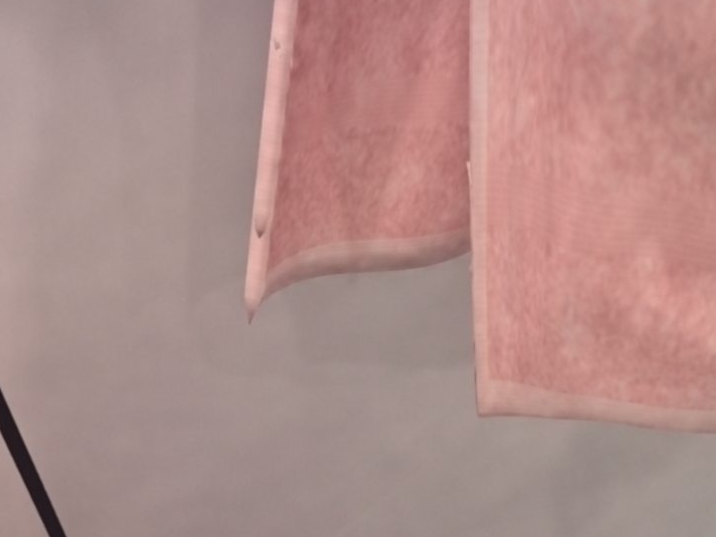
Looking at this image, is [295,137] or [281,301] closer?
[295,137]

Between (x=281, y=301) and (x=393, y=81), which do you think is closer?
(x=393, y=81)

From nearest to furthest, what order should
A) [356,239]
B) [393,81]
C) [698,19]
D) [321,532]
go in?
[698,19] → [393,81] → [356,239] → [321,532]

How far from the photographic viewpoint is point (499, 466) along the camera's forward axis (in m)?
0.357

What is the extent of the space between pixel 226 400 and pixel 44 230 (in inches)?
3.18

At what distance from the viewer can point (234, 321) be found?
11.01 inches

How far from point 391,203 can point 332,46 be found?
0.037 meters

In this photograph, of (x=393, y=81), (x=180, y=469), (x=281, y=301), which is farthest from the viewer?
(x=180, y=469)

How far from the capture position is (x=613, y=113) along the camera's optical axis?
0.117 m

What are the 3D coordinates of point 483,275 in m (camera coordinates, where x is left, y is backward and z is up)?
(-0.017, -0.150, -0.001)

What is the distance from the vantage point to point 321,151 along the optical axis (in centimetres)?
18.3

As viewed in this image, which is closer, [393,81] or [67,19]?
[393,81]

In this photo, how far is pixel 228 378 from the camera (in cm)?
29.7

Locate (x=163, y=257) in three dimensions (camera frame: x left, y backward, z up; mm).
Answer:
(45, -258, 3)

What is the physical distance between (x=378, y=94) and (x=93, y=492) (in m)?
0.193

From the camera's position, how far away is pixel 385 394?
31.5 cm

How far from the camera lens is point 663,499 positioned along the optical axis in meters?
0.395

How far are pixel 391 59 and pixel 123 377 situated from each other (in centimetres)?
14.7

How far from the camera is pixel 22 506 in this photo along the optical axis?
32.5 cm

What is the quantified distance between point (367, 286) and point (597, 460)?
130 millimetres

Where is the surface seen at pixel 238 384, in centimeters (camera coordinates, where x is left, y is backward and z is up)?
(3.2, -29.9, -3.1)

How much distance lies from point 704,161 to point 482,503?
27.0 centimetres

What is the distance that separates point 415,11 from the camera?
16.6 cm
